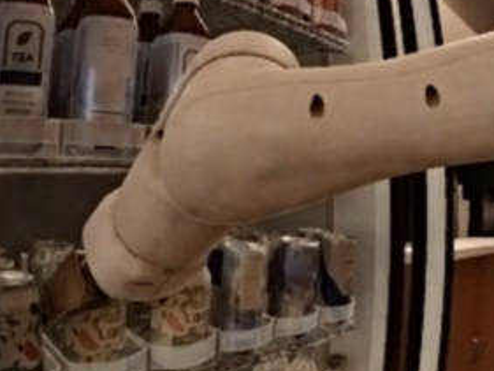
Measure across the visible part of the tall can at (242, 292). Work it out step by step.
Real size ~ 11.0 cm
Opposite edges: (240, 330), (246, 240)
Apparent size = sqrt((246 - 240)**2 + (330 - 240)**2) = 90 px
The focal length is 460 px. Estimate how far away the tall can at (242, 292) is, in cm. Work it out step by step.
Distance from the camera = focal length * real size / apparent size = 460 * 11.0 / 90 = 56.2 cm
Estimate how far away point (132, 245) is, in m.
0.299
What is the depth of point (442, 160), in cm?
19.3
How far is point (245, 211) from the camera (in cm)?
22.7
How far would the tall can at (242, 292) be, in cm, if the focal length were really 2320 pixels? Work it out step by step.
Distance from the camera = focal length * real size / apparent size = 2320 * 11.0 / 90 = 283.6 cm
